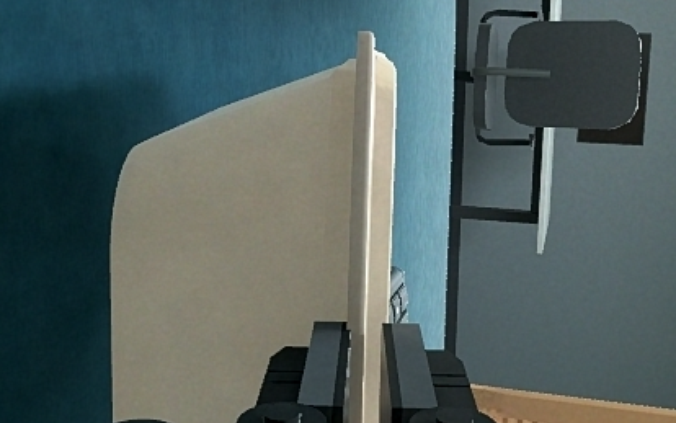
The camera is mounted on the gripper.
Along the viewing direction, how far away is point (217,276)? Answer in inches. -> 6.6 in
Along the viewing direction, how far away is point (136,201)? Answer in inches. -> 6.9 in
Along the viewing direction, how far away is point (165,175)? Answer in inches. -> 6.9 in
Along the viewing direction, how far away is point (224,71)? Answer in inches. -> 14.6 in
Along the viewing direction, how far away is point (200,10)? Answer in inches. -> 13.5 in
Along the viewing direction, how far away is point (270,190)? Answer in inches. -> 6.4 in
